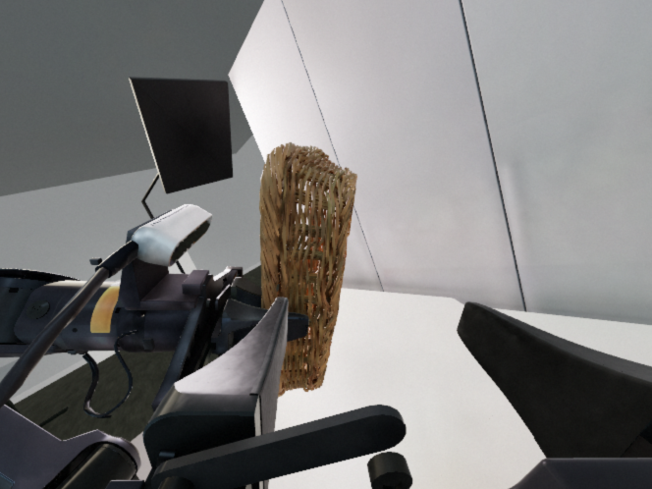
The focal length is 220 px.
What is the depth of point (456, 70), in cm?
45.8
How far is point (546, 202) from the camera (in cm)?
44.8
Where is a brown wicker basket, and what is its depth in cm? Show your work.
Position in the image: (323, 292)
Edges: (261, 266), (342, 278)
Apparent size = sqrt((342 - 261)^2 + (278 - 266)^2) = 82 px
Physical size: about 7.0 cm
Depth = focal length * physical size / apparent size = 220 * 7.0 / 82 = 18.8 cm
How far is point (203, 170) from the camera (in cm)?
110.8
